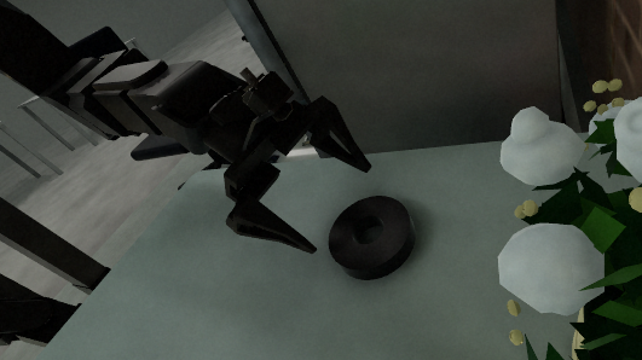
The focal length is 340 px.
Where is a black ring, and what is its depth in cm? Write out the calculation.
Location: (392, 242)
Edge pixels: (332, 258), (410, 219)
Span in the image = √((410 - 332)² + (258 - 219)²) = 87 px
Physical span ≈ 7.9 cm
Distance = focal length · physical span / span in the image = 340 · 7.9 / 87 = 30.9 cm
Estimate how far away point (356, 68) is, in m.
0.70
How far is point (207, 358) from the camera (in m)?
0.30
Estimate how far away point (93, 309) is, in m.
0.42
